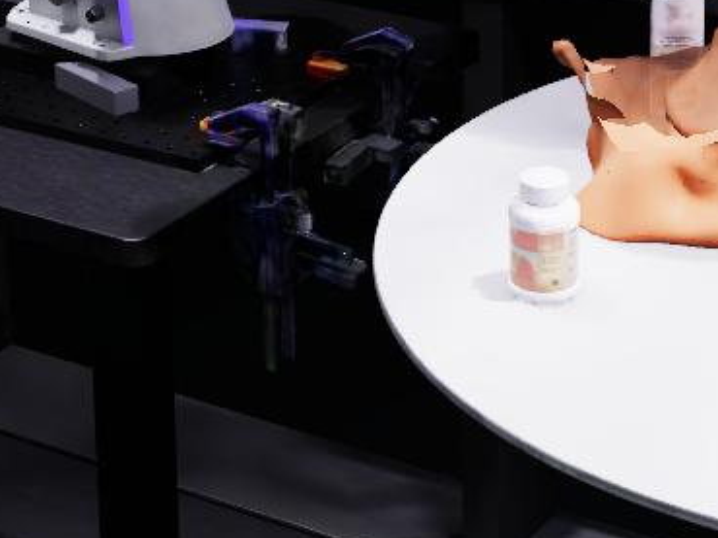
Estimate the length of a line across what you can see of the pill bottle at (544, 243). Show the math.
Actual size ≈ 7.9 cm
Edges: (544, 205), (544, 302)
Size in the image = 302 - 205 = 97 px
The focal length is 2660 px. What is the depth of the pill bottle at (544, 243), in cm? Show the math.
Distance from the camera = focal length * actual size / size in the image = 2660 * 7.9 / 97 = 216.6 cm
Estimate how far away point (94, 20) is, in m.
2.516
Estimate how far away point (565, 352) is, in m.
2.019
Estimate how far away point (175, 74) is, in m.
2.529
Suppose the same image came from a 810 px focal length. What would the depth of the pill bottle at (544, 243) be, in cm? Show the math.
Distance from the camera = focal length * actual size / size in the image = 810 * 7.9 / 97 = 66.0 cm
